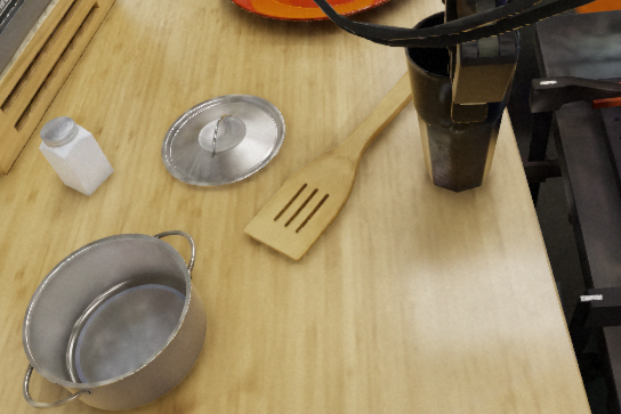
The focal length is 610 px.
<question>Please check if the silver pot at <123, 345>'s width goes beyond 7 centimetres.</question>
<answer>yes</answer>
<question>What's the overall length of the salt shaker at <67, 161>?</question>
<answer>around 7.3 centimetres</answer>
<question>How much distance separates the camera from the wooden slotted spatula at <320, 203>?</question>
<answer>around 51.6 centimetres</answer>
<question>What's farther from the viewpoint: the silver pot at <123, 345> or the silver pot lid at <223, 139>?</question>
<answer>the silver pot lid</answer>
